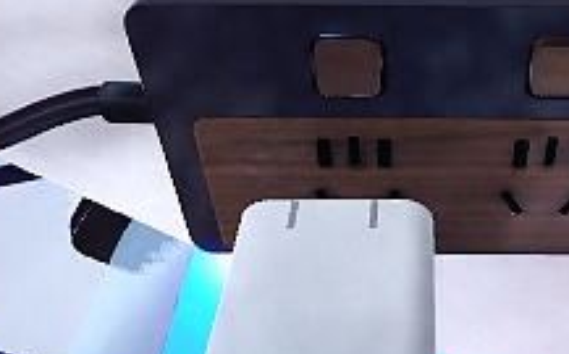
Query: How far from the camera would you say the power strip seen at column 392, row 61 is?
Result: 12.9cm.
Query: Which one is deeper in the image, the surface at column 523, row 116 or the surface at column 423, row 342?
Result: The surface at column 523, row 116.
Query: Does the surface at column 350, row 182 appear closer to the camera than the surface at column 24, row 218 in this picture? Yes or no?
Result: Yes.
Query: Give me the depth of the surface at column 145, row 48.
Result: 13.6cm.
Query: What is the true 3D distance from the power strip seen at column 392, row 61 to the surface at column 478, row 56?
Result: 1.7cm.
